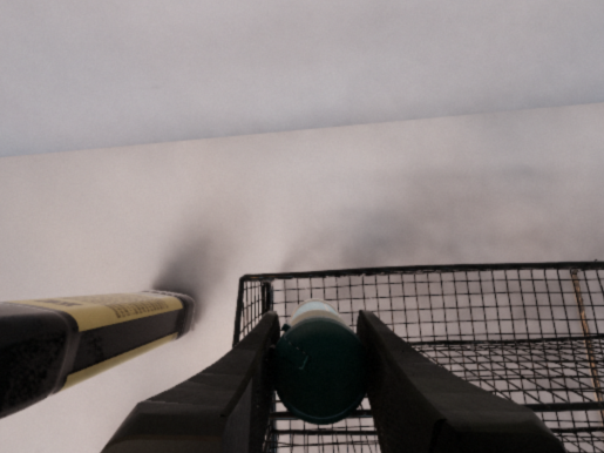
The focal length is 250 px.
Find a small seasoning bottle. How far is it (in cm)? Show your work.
Pixel: (311, 371)
Endpoints: (278, 396), (356, 334)
Size in the image = √((356 - 278)² + (396 - 334)²) = 100 px
True size ≈ 3.5 cm
Depth = focal length × true size / size in the image = 250 × 3.5 / 100 = 8.8 cm
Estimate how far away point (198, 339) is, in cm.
27.9
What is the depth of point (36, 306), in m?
0.14
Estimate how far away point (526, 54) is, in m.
0.23
